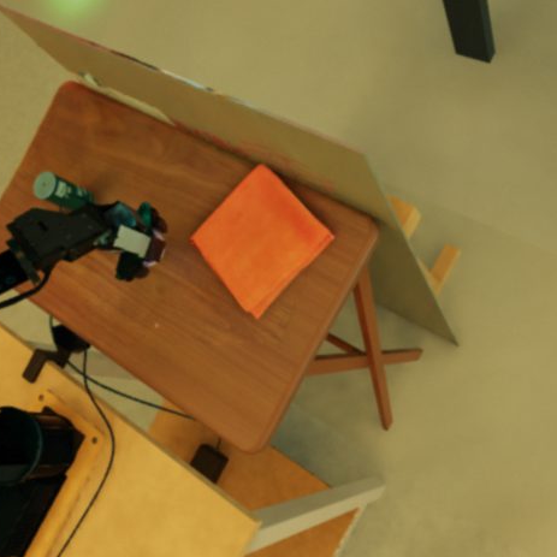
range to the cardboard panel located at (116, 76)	0.827 meters
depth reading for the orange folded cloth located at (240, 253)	0.776 meters
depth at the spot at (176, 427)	1.424 meters
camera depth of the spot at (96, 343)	0.857 meters
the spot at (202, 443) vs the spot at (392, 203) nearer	the spot at (392, 203)
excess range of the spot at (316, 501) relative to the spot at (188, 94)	0.260 meters
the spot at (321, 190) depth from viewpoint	0.758 meters
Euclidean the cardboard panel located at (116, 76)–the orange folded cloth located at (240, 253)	0.292 meters
